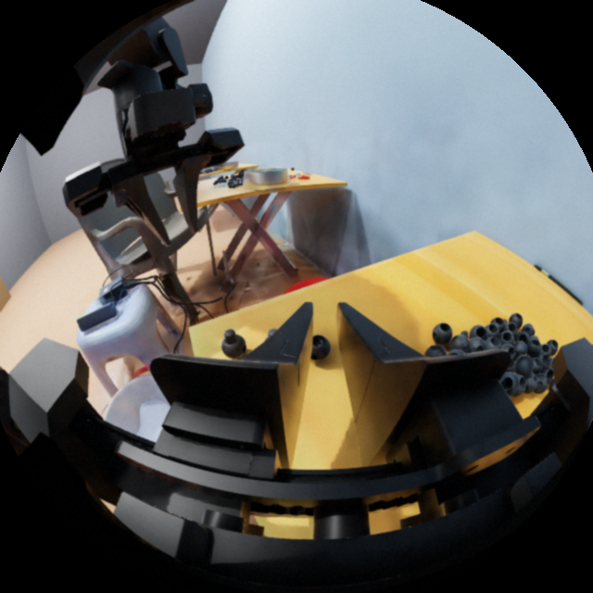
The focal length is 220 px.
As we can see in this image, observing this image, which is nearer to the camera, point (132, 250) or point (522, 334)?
point (522, 334)

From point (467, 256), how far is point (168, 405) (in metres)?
0.801

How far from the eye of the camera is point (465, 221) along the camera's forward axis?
41.2cm

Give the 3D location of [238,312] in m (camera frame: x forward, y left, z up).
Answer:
(0.190, 0.051, -0.014)

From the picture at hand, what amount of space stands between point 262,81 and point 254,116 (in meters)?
0.328

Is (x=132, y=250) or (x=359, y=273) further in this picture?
(x=132, y=250)

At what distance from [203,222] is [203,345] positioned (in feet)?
2.974

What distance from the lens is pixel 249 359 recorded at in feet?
0.190

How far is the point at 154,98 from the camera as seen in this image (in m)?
0.084

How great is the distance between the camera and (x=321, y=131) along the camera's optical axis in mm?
763

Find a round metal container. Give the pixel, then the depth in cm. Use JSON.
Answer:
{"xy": [277, 176], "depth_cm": 61.2}

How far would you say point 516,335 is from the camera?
0.136m

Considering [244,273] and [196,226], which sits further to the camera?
[244,273]

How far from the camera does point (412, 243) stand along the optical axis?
23.30 inches

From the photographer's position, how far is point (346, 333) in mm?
87

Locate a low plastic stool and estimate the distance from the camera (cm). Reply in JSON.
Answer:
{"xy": [135, 334], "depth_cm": 46.6}

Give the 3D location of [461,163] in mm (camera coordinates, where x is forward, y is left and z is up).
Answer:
(355, -394, 317)

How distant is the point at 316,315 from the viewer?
186 mm

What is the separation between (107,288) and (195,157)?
0.606 meters

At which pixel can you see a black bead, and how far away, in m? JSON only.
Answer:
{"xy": [227, 350], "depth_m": 0.140}
